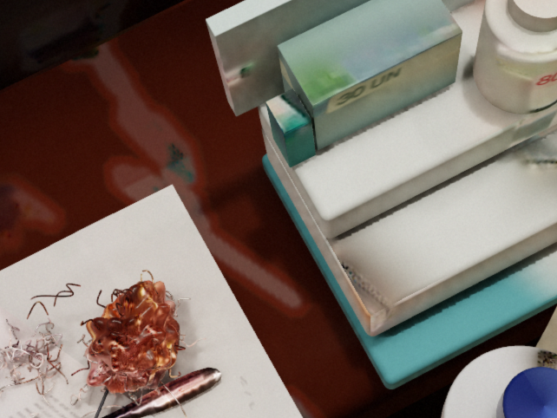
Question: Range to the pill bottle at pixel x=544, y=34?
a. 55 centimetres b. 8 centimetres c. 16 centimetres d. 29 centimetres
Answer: a

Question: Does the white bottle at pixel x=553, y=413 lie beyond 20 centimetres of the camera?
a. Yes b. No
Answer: a

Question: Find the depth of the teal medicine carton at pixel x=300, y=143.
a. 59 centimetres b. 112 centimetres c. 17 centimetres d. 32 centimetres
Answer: a

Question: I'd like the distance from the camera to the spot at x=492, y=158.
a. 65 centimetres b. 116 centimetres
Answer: a

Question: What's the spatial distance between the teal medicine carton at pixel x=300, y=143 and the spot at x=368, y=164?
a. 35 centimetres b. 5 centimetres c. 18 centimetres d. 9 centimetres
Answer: b

